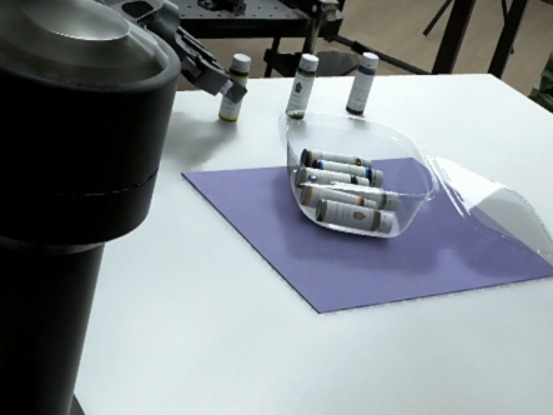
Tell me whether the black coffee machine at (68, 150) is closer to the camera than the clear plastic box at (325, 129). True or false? True.
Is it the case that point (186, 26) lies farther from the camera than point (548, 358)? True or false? True.
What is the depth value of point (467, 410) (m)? 1.013
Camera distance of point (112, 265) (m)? 1.078
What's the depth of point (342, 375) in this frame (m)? 1.013
